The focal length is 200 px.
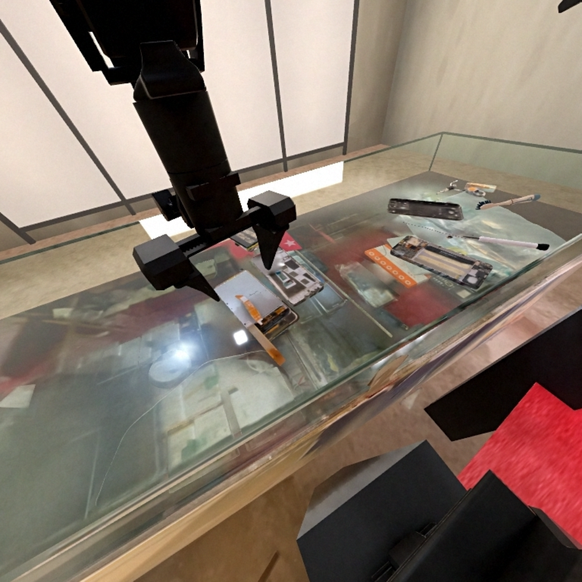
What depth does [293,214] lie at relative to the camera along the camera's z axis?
0.851 feet

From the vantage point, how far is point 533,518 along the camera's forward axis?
0.214ft

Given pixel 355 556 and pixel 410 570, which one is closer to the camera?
pixel 410 570

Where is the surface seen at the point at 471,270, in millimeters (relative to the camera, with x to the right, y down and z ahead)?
(283, -31, 316)

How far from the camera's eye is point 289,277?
1.147 feet

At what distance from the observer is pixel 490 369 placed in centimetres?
58.6

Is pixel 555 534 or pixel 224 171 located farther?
pixel 224 171

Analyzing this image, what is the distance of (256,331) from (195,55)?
275 millimetres

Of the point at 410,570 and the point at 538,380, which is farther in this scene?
the point at 538,380

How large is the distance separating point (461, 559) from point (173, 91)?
9.87 inches

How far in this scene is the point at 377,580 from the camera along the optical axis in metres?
0.136

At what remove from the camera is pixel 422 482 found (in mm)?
173

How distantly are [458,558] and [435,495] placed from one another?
15.3 centimetres

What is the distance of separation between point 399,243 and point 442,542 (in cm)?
39.1

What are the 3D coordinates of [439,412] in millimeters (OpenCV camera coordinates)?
(636, 522, 867)

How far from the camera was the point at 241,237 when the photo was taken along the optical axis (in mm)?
445

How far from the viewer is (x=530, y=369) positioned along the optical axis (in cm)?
49.7
